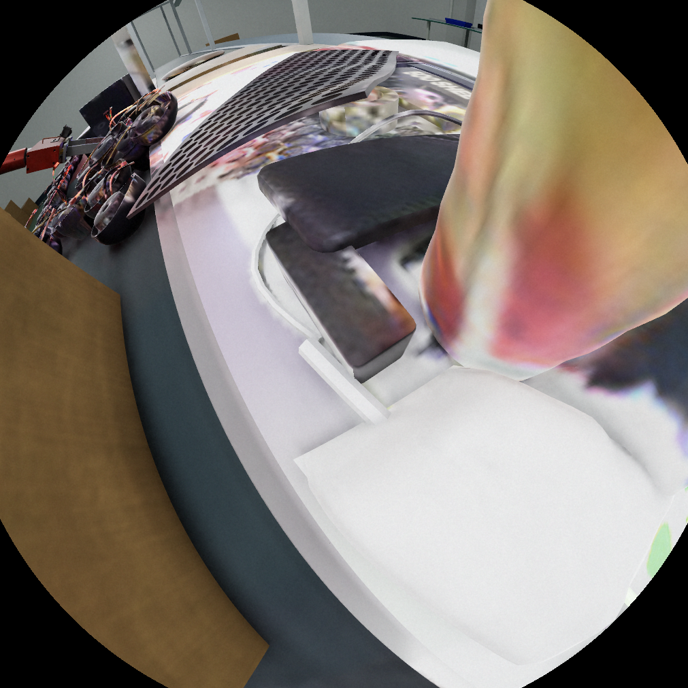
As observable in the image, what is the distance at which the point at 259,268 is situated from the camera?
116 millimetres

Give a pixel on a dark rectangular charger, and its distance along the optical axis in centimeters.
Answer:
(373, 344), 7.2 centimeters

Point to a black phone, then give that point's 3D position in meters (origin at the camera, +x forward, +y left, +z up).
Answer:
[397, 168], at (0.100, -0.024, 0.078)

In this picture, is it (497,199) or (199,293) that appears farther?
(199,293)

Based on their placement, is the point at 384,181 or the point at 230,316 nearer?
the point at 384,181

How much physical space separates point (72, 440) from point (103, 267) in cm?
21.3

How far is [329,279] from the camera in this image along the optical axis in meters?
0.08

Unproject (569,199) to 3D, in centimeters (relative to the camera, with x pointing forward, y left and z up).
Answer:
(2.3, -3.1, 2.0)

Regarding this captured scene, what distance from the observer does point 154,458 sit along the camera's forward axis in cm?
13.4

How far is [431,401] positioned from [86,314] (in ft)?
0.72

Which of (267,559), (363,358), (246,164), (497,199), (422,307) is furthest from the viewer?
(246,164)

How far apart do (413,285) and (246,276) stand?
0.07 metres

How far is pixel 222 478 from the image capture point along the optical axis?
13.0 centimetres

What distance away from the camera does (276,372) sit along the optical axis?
10.4 centimetres

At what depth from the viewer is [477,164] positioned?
0.119 feet

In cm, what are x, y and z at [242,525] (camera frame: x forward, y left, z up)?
(12.1, 5.8, -10.4)

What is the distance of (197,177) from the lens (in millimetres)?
151

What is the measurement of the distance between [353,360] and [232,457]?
0.359 feet

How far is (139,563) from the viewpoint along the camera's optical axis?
7.1 centimetres
